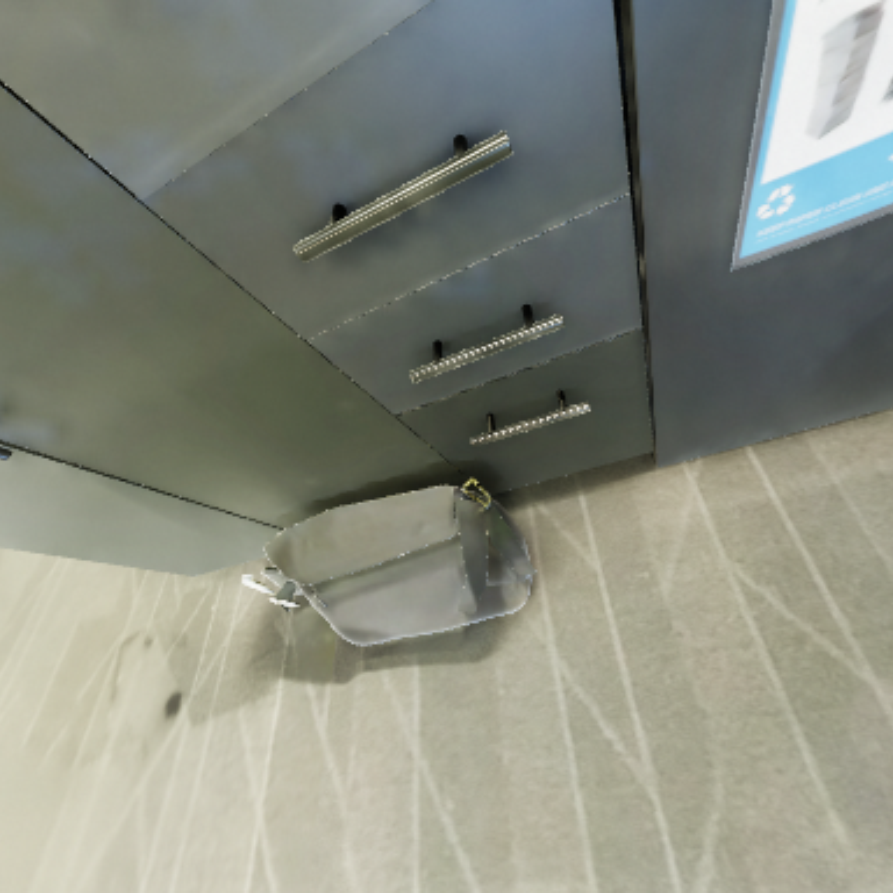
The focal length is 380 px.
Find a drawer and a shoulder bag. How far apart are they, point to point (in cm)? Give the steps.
Drawer: at (580, 419), depth ~ 52.8 cm
Shoulder bag: at (331, 561), depth ~ 62.2 cm
Difference in the image plane ~ 45.2 cm
Depth difference = 62.2 - 52.8 = 9.4 cm
Distance = sqrt(difference in the image plane**2 + depth difference**2) = sqrt(45.2**2 + 9.4**2) = 46.2 cm
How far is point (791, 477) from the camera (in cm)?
62.6
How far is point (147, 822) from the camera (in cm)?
78.8
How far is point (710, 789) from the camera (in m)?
0.498
